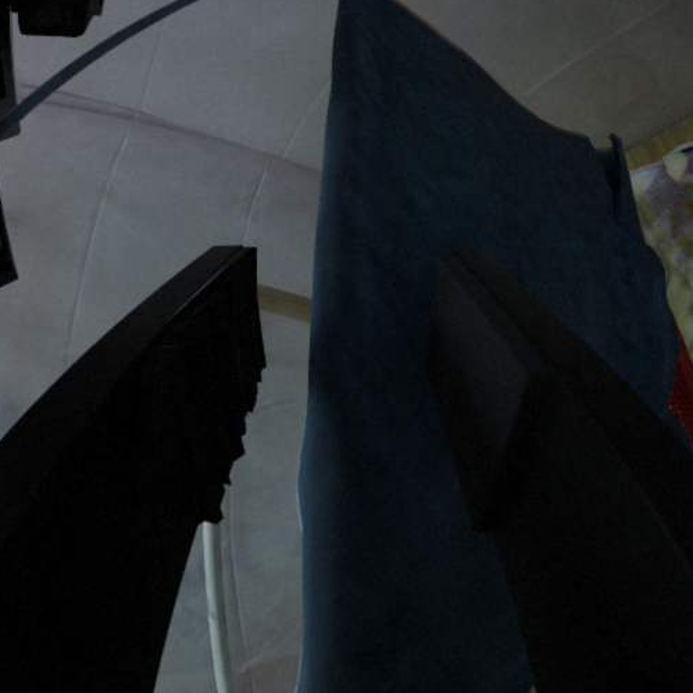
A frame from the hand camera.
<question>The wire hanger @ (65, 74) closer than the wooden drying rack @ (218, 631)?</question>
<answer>Yes</answer>
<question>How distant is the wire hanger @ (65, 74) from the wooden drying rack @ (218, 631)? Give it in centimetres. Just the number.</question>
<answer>31.4</answer>
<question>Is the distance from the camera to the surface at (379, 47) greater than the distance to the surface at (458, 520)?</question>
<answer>Yes</answer>
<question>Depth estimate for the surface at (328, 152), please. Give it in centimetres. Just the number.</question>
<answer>10.2</answer>
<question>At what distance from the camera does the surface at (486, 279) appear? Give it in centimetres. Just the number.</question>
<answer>6.1</answer>
